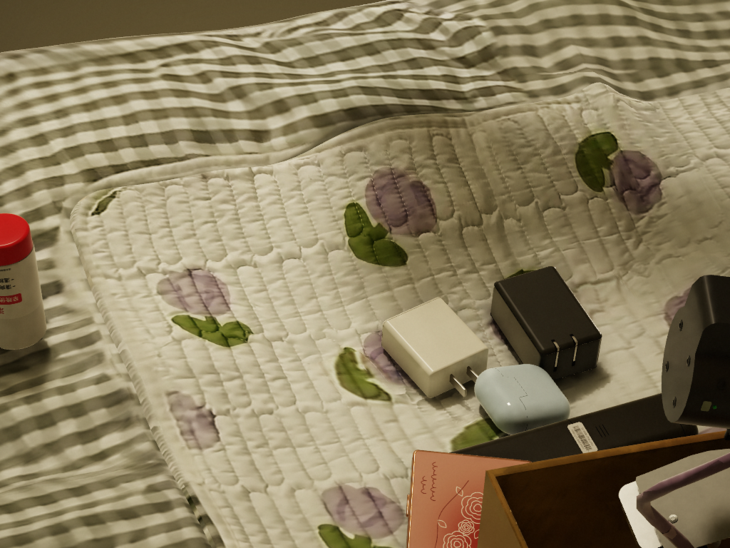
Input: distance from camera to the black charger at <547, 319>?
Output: 1.71 meters
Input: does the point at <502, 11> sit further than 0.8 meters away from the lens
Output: Yes
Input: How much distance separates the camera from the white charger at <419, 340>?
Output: 1.70 meters
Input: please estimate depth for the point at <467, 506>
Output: 1.58 meters
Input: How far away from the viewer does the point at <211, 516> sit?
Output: 1.56 meters
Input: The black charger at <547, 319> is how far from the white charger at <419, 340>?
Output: 0.08 meters
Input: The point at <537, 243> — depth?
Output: 1.79 meters
